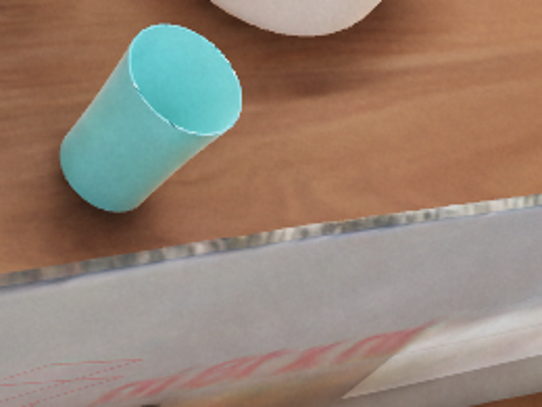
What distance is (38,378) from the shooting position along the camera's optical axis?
1.23 m

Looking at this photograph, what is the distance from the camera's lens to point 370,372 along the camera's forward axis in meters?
1.43

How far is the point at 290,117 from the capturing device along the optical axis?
1.43m

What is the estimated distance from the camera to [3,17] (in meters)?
1.38

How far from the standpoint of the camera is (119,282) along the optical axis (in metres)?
1.13

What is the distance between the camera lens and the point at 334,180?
4.676ft

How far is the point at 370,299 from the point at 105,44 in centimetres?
17.2

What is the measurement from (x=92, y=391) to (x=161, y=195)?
0.359ft

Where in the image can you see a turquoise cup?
(115, 155)

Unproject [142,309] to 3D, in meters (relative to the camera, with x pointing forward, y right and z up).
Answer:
(1.181, -0.043, -0.036)

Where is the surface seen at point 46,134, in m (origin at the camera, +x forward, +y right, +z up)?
(1.356, -0.086, 0.027)

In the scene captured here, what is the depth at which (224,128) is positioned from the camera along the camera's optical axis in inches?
51.96

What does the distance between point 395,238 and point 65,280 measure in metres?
0.16

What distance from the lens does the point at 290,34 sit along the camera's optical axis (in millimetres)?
1447
